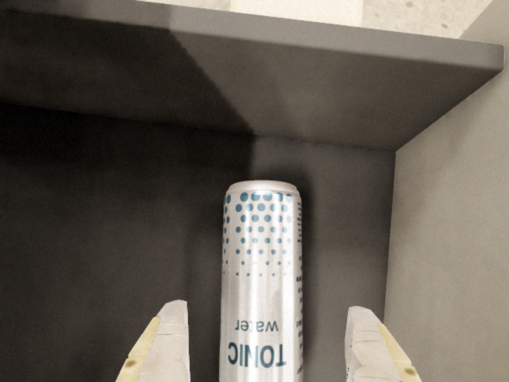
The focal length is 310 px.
### How far do the arm's fingertips sit from the spot at [68, 66]?
A. 36.3 cm
B. 145.6 cm
C. 18.1 cm
D. 72.7 cm
C.

### I need to point straight at the spot at [313, 340]. How much left/right, how much up/down?
A. left by 3.3 cm / down by 5.7 cm
B. right by 3.3 cm / down by 5.7 cm
C. left by 3.3 cm / up by 5.7 cm
D. right by 3.3 cm / up by 5.7 cm
B.

### Test item: indicate whether the spot at [35, 92] is located left or right of the gripper.
A. left
B. right
A.

### vertical distance from gripper axis to the spot at [35, 92] (gripper frame)?
A. up by 11.6 cm
B. down by 11.6 cm
A.

### how far ahead of the gripper tips is the spot at [35, 92] along its axis
A. 5.1 cm
B. 9.6 cm
C. 33.2 cm
D. 17.9 cm
B.

